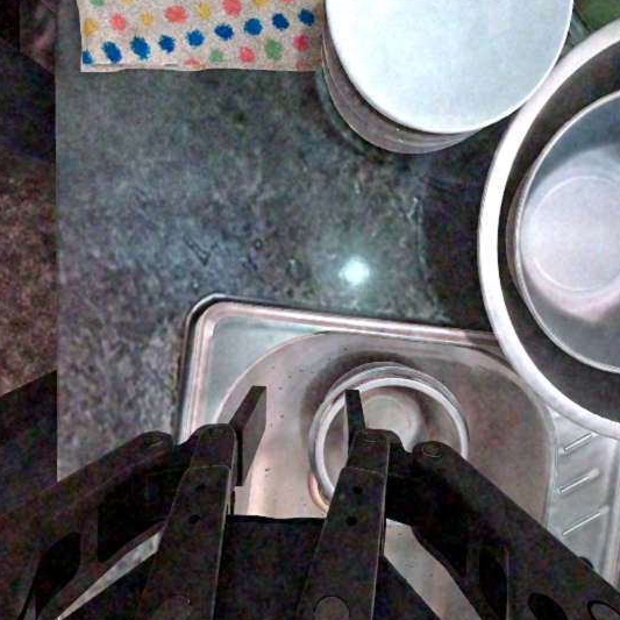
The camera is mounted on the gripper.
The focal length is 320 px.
[request] For the spot at pixel (542,453) and the polka dot cloth at (270,23), whose distance to the camera is larger?
[reply] the spot at pixel (542,453)
[request] The spot at pixel (147,139): less than 11 cm from camera? Return a boolean.
[reply] false
[request] Estimate the true distance between the spot at pixel (5,13) and the polka dot cloth at (270,23).
[reply] approximately 122.9 cm
[request] I need to know which is nearer the camera, the spot at pixel (439,84) or the spot at pixel (5,13).
[reply] the spot at pixel (439,84)
[request] Quick one: depth of the spot at pixel (565,177)?
[reply] approximately 24.4 cm
